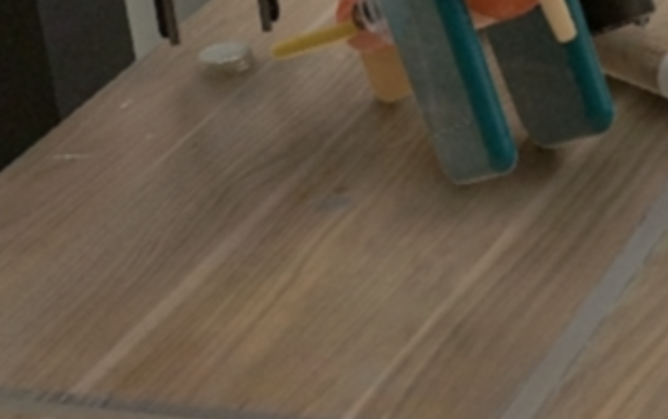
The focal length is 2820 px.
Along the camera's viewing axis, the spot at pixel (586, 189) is 1.76 meters out.
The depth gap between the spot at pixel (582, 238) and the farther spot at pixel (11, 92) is 0.74 meters.
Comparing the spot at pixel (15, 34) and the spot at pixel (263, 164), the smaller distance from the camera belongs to the spot at pixel (263, 164).
